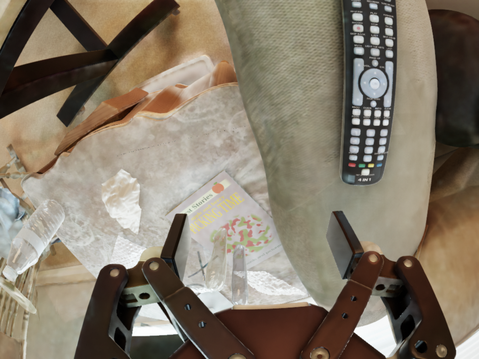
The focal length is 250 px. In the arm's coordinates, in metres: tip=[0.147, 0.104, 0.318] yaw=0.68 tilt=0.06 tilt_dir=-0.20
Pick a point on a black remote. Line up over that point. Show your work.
Black remote: at (359, 164)
Going straight down, the gripper lands at: (241, 112)
Error right in the image ≈ 0.101 m
Error up in the image ≈ 0.004 m
Image right, in the arm's axes = (cos(yaw), sin(yaw)) = (cos(0.68), sin(0.68)) = (0.778, 0.629)
Image up, in the arm's axes = (-sin(yaw), cos(yaw)) = (-0.629, 0.778)
Move = error right × image right + error up × image up = 0.101 × (0.778, 0.629) + 0.004 × (-0.629, 0.778) = (0.076, 0.067) m
Target = tip + move = (0.147, 0.104) + (0.076, 0.067) = (0.223, 0.171) m
Distance to move = √(0.076² + 0.067²) = 0.101 m
Lined up before moving (within 0.02 m)? 0.101 ≥ 0.02, so no
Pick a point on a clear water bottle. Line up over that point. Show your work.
Clear water bottle: at (23, 258)
Going straight down, the gripper lands at: (241, 112)
Error right in the image ≈ -0.392 m
Error up in the image ≈ -0.177 m
Image right, in the arm's axes = (cos(yaw), sin(yaw)) = (cos(0.68), sin(0.68)) = (0.778, 0.629)
Image up, in the arm's axes = (-sin(yaw), cos(yaw)) = (-0.629, 0.778)
Move = error right × image right + error up × image up = -0.392 × (0.778, 0.629) + (-0.177) × (-0.629, 0.778) = (-0.194, -0.384) m
Target = tip + move = (0.147, 0.104) + (-0.194, -0.384) = (-0.047, -0.280) m
Distance to move = √((-0.194)² + (-0.384)²) = 0.430 m
Lined up before moving (within 0.02 m)? 0.430 ≥ 0.02, so no
